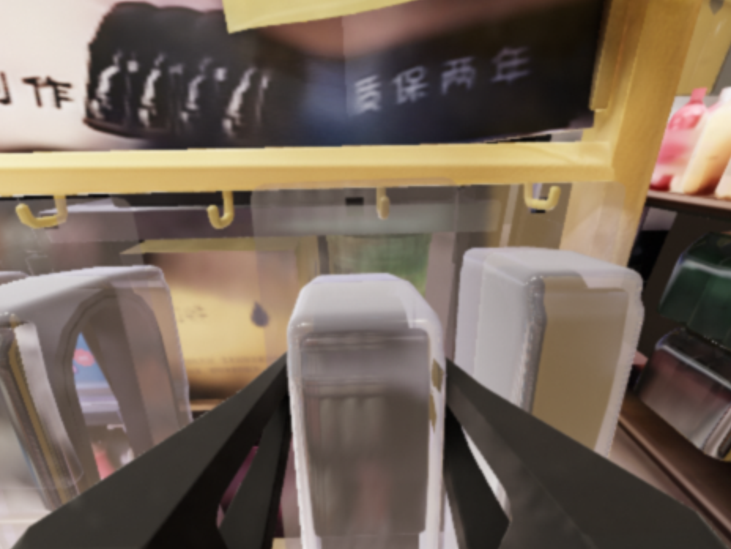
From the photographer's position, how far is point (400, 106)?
175mm

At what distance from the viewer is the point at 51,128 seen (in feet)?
0.564

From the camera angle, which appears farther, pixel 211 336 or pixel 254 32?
pixel 211 336

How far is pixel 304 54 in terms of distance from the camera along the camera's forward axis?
18.2cm

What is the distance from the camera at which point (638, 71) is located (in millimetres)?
142

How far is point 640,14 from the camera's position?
0.453 ft

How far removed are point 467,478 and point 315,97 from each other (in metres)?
0.205

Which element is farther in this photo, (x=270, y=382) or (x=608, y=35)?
(x=608, y=35)

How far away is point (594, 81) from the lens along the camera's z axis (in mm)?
149

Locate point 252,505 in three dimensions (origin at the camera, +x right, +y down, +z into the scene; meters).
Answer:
(-0.032, 0.065, 0.080)

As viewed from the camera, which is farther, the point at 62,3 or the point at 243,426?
the point at 62,3

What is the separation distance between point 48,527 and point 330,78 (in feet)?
0.697

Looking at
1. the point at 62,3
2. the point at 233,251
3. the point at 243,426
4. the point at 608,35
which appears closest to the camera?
the point at 243,426

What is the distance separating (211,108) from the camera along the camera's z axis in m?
0.181

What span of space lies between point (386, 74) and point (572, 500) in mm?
201

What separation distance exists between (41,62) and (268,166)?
15.1 cm

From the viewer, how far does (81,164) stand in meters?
0.142

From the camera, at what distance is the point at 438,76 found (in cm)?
16.8

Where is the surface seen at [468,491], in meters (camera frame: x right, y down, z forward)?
(0.029, 0.062, 0.083)

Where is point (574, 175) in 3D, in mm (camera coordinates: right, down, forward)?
(106, -50, 154)

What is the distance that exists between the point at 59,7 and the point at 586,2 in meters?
0.276

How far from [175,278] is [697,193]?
4.544 feet

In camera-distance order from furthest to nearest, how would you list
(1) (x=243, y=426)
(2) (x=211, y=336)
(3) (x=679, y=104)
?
(3) (x=679, y=104) → (2) (x=211, y=336) → (1) (x=243, y=426)
